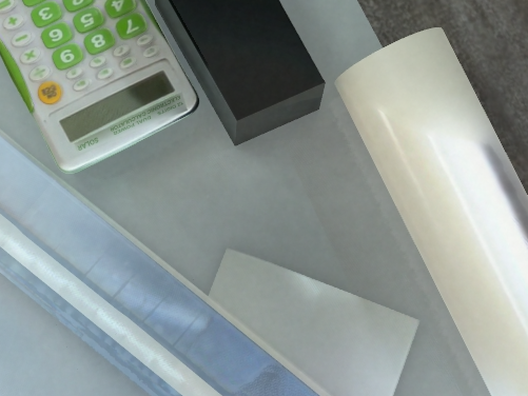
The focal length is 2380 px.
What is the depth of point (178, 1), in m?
1.612
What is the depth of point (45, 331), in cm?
167.2
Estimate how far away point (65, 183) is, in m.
1.684
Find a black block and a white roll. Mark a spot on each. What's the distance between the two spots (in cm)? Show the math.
Black block: pixel (251, 78), depth ≈ 160.4 cm
White roll: pixel (461, 243), depth ≈ 160.1 cm
Difference across the image ≈ 18.0 cm
Depth difference = 160.4 − 160.1 = 0.3 cm
Straight-line distance = √(difference across the image² + depth difference²) = √(18.0² + 0.3²) = 18.0 cm
